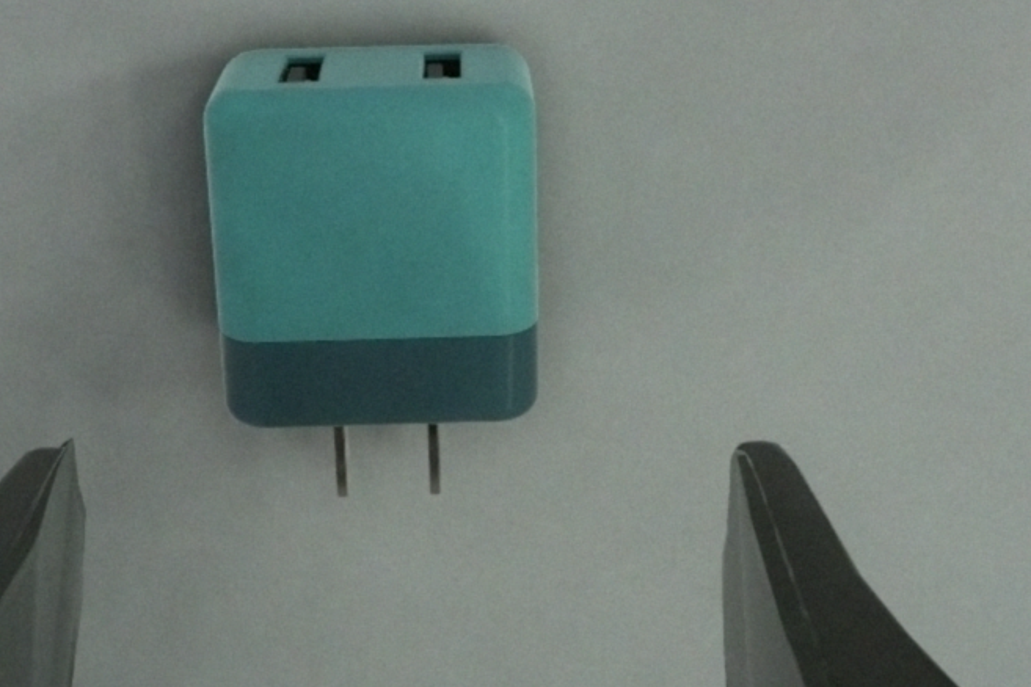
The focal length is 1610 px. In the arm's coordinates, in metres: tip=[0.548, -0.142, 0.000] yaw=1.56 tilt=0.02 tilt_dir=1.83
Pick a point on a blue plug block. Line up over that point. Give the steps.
Blue plug block: at (333, 185)
Where the gripper would land: (400, 371)
Error right in the picture ≈ -0.007 m
Error up in the picture ≈ 0.025 m
Picture right, in the arm's axes = (cos(yaw), sin(yaw)) = (cos(1.56), sin(1.56)) = (0.011, 1.000)
Picture up, in the arm's axes = (-sin(yaw), cos(yaw)) = (-1.000, 0.011)
Move = error right × picture right + error up × picture up = -0.007 × (0.011, 1.000) + 0.025 × (-1.000, 0.011) = (-0.025, -0.007) m
Target = tip + move = (0.548, -0.142) + (-0.025, -0.007) = (0.523, -0.149) m
Distance to move = √((-0.025)² + (-0.007)²) = 0.026 m
Already lined up (within 0.02 m)? 0.026 ≥ 0.02, so no
